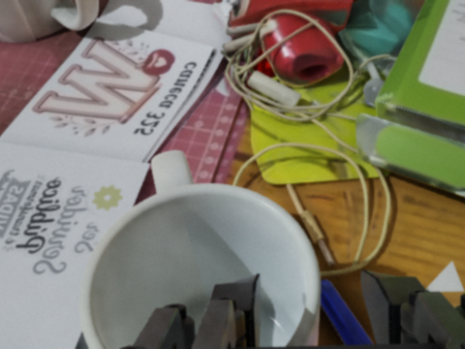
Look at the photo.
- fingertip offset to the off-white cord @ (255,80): Left by 1.0 inches, then up by 3.0 inches, then forward by 6.3 inches.
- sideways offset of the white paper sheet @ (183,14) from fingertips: Left by 2.9 inches.
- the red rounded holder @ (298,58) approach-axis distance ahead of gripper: 6.2 inches.
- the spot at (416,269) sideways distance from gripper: Right by 2.3 inches.
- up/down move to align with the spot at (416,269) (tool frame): Down by 0.8 inches.
